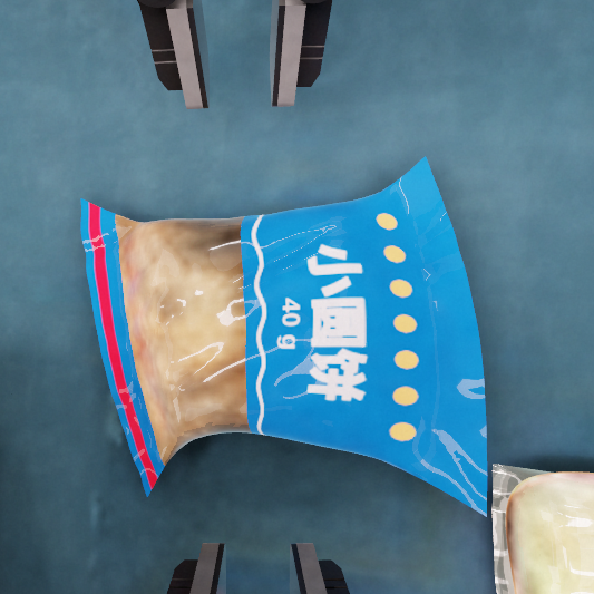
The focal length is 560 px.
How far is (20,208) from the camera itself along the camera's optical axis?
0.253 m

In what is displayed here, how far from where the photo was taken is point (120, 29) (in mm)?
261

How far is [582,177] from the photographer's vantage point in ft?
0.750

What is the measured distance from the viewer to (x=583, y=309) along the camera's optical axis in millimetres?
220

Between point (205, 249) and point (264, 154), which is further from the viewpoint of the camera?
point (264, 154)

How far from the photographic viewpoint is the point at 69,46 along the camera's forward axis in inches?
10.34

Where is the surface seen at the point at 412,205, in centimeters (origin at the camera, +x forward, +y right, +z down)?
(20.3, 3.9, -2.9)

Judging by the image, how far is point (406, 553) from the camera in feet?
0.691

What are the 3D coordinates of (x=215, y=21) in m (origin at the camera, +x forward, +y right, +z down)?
(0.256, -0.036, -0.114)

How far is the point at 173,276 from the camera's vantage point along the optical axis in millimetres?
185

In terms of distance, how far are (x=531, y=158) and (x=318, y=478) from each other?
148 mm

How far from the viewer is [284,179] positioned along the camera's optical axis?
0.792 ft

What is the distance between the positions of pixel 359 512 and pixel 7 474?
0.154 metres

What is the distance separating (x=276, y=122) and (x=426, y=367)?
121 mm

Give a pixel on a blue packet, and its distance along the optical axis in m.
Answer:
(227,352), 0.178 m

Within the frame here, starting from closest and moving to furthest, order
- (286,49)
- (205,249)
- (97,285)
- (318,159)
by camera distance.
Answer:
(286,49) < (205,249) < (97,285) < (318,159)

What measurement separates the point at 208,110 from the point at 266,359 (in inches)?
4.95

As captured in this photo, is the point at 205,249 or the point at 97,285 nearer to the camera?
the point at 205,249
